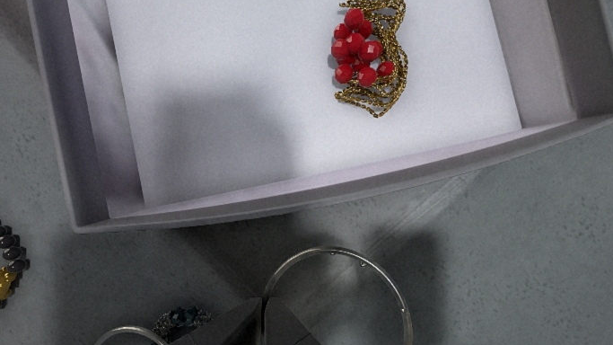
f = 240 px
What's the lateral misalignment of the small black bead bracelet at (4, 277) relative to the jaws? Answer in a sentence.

Laterally, the small black bead bracelet at (4, 277) lies away from the gripper tips by 4.9 in left.

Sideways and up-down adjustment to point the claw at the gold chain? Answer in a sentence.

Lining the jaws up with the gold chain requires a translation of 1.3 in right and 4.3 in up.

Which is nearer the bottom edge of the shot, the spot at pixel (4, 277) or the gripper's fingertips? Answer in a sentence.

The gripper's fingertips are nearer the bottom of the shot than the spot at pixel (4, 277).

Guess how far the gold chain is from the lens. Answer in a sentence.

In camera coordinates, the gold chain has a depth of 4.3 in.

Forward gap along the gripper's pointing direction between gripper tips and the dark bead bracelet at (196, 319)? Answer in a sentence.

For the fingertips to be even with the dark bead bracelet at (196, 319), the arm must advance 1.0 in.

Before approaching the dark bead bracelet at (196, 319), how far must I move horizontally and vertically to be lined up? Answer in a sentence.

Aiming the tool tip at the dark bead bracelet at (196, 319) without moving forward requires 1.4 in left and 0.6 in down.

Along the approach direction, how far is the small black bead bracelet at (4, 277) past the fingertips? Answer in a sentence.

The axial distance from the jaws to the small black bead bracelet at (4, 277) is 1.0 in.

